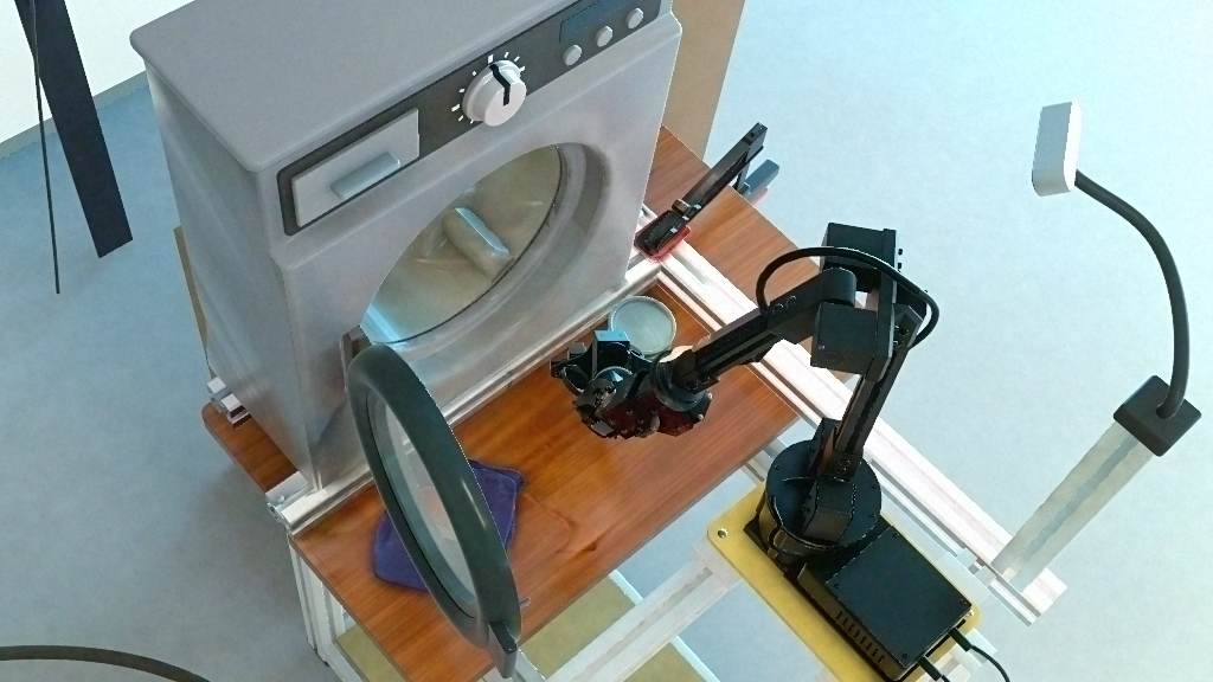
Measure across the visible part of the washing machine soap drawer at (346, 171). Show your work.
True size ≈ 10.1 cm
Edge pixels: (294, 203), (417, 130)
Size in pixels = sqrt((417 - 294)^2 + (203 - 130)^2) = 143 px
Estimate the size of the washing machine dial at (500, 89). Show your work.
True size ≈ 4.9 cm
Edge pixels: (470, 119), (519, 71)
Size in pixels = sqrt((519 - 470)^2 + (119 - 71)^2) = 69 px
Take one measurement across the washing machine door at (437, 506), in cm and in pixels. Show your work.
True size ≈ 24.7 cm
Edge pixels: (360, 352), (515, 662)
Size in pixels = sqrt((515 - 360)^2 + (662 - 352)^2) = 347 px
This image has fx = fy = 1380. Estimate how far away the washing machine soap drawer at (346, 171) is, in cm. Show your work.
Depth = focal length * true size / size in pixels = 1380 * 10.1 / 143 = 97.5 cm
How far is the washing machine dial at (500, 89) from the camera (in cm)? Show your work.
Depth = focal length * true size / size in pixels = 1380 * 4.9 / 69 = 98.0 cm
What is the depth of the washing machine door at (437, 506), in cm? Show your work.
Depth = focal length * true size / size in pixels = 1380 * 24.7 / 347 = 98.2 cm
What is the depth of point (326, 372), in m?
1.081
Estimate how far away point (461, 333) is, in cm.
127.4
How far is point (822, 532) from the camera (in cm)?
114.1
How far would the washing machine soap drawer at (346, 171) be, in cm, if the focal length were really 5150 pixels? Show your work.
Depth = focal length * true size / size in pixels = 5150 * 10.1 / 143 = 363.7 cm
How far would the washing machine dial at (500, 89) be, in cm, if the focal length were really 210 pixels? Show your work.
Depth = focal length * true size / size in pixels = 210 * 4.9 / 69 = 14.9 cm
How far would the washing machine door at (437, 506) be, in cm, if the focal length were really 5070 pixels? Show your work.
Depth = focal length * true size / size in pixels = 5070 * 24.7 / 347 = 360.9 cm
